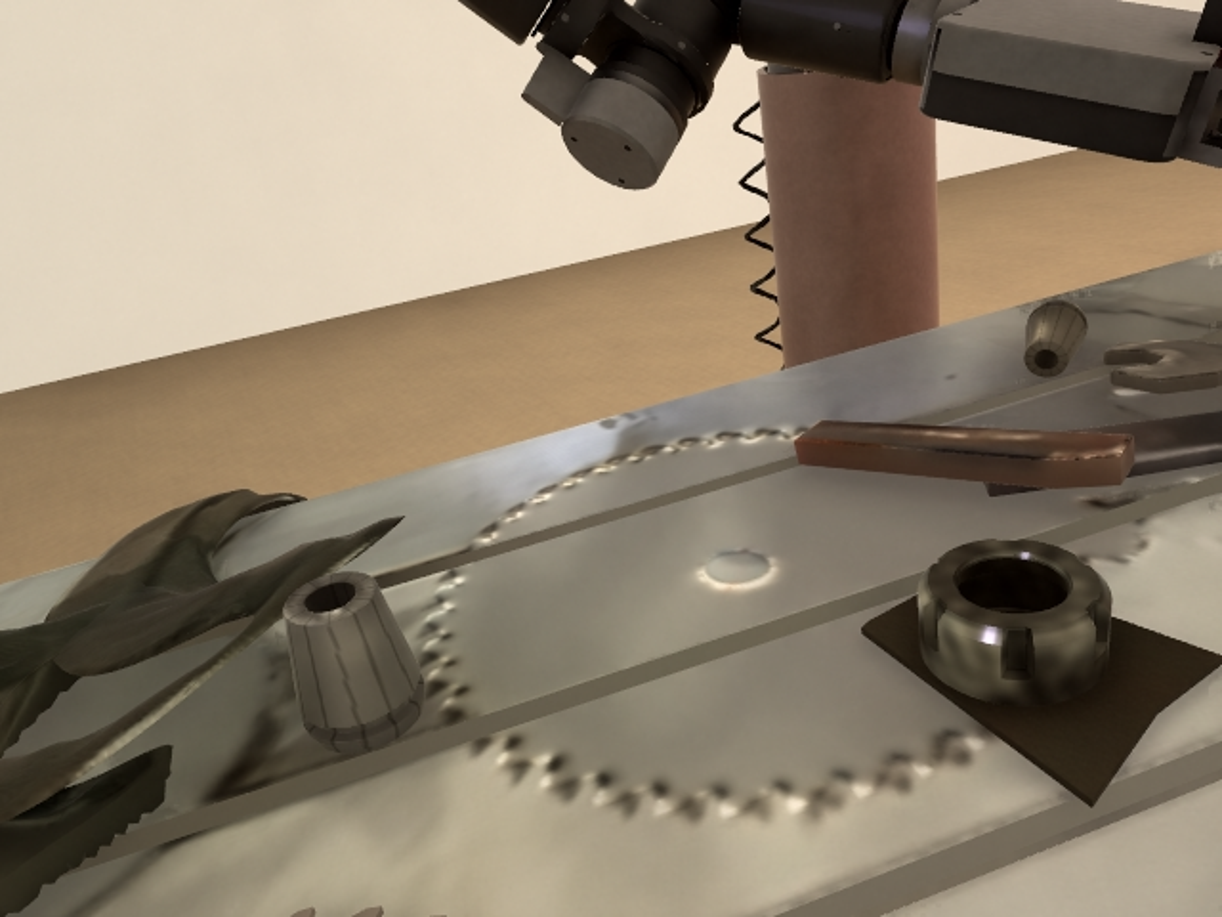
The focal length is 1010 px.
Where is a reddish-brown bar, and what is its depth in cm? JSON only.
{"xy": [974, 459], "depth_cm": 31.8}
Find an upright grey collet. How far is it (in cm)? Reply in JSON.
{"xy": [342, 707], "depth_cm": 25.6}
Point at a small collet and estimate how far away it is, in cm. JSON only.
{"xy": [1054, 325], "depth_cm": 39.3}
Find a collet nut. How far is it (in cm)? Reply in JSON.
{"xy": [957, 612], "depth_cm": 23.7}
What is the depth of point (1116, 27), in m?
0.46
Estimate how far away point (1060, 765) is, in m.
0.22
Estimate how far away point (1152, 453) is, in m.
0.32
